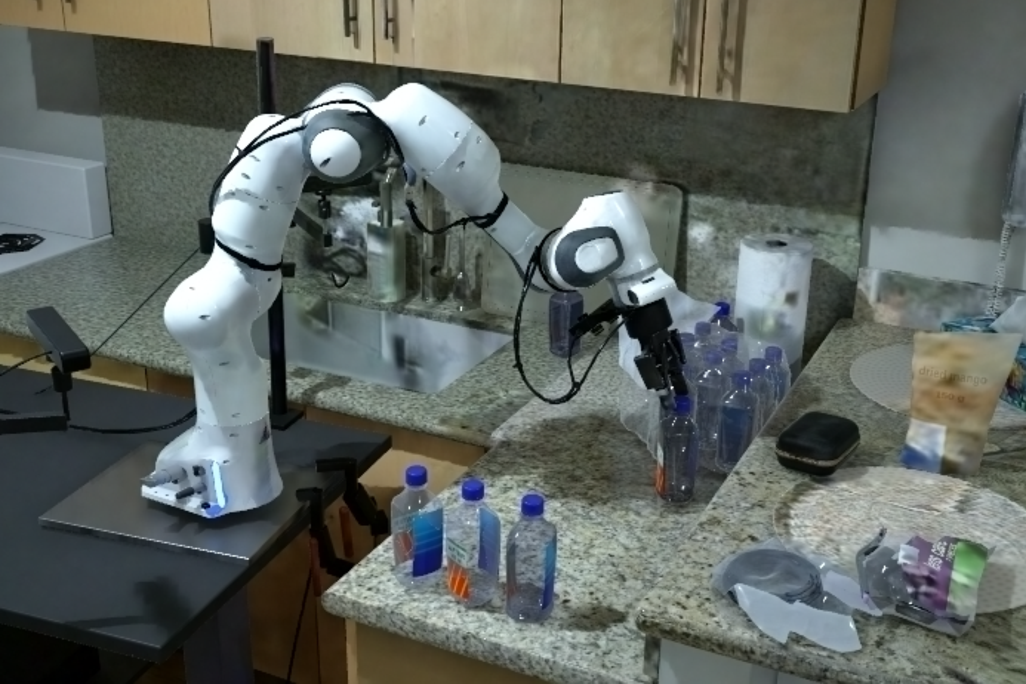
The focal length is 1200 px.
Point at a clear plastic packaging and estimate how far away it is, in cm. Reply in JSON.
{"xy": [782, 594], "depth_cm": 146.3}
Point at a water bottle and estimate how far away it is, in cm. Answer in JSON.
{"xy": [538, 547], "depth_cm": 158.5}
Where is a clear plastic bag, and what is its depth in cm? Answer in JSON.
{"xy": [920, 587], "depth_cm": 144.2}
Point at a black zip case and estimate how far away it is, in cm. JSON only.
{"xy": [831, 446], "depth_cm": 178.6}
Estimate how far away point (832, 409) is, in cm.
205.1
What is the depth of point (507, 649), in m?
1.595
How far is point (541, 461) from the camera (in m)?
2.092
